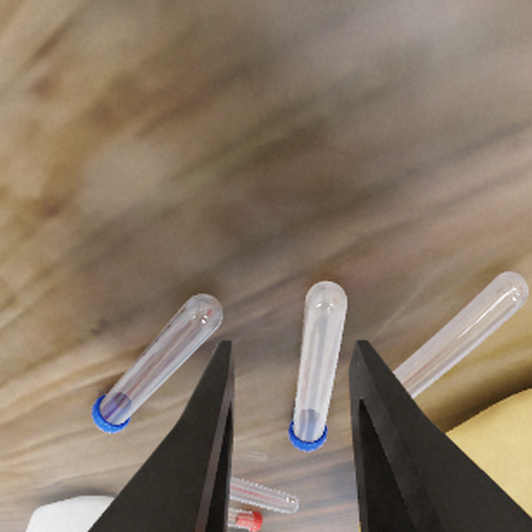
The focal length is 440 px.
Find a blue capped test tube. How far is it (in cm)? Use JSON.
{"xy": [315, 396], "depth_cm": 14.1}
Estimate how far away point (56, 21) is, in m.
0.070
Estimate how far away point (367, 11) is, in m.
0.069
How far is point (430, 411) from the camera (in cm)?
17.2
